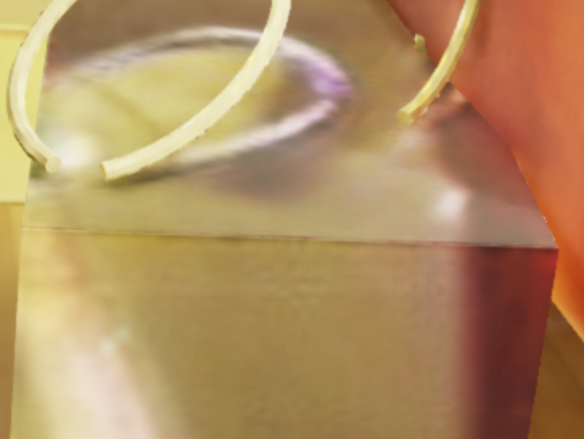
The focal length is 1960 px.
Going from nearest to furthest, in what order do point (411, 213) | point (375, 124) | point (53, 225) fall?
point (53, 225) < point (411, 213) < point (375, 124)

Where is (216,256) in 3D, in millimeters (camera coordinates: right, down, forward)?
(-22, 11, 578)

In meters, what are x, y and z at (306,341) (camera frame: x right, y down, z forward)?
(0.004, 0.037, 0.593)

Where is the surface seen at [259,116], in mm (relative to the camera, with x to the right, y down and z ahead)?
(-11, -35, 672)

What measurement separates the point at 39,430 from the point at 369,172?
135mm

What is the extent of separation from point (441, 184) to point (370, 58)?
12.5 centimetres

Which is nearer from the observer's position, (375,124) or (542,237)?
(542,237)

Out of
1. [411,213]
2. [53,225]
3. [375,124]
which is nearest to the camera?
[53,225]

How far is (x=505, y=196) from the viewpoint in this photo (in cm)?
62.6

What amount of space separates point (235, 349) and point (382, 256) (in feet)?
0.172

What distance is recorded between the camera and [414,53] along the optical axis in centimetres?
75.4

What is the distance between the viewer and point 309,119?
26.53 inches

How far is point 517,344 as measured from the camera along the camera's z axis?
1.981ft

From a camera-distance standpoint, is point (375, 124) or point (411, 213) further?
point (375, 124)

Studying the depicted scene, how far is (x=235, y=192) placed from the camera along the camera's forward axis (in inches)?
23.88

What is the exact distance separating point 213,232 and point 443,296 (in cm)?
7.4

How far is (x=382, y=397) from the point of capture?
605 mm

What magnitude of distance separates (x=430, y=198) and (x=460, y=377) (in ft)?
0.188

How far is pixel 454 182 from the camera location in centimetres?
63.3

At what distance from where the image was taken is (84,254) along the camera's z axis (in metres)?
0.572

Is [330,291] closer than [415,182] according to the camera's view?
Yes

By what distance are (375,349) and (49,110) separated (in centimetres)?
14.4

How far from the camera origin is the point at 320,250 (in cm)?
58.2
